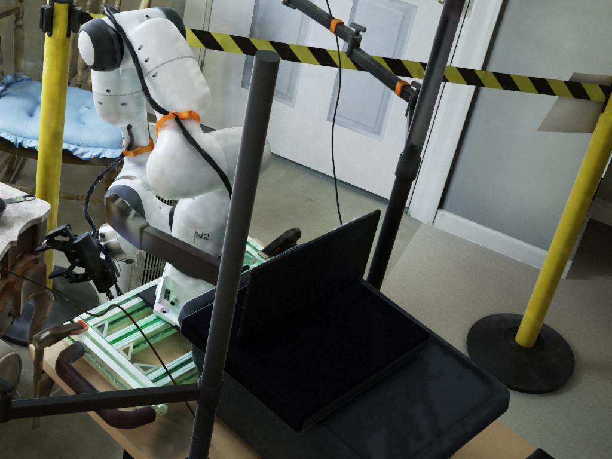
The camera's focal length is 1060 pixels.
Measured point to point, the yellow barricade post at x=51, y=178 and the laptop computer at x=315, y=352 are 131 centimetres apart.
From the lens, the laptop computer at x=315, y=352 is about 182 centimetres away.
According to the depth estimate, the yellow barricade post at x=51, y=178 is 287 centimetres from the camera.
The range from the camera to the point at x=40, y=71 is 383 centimetres.
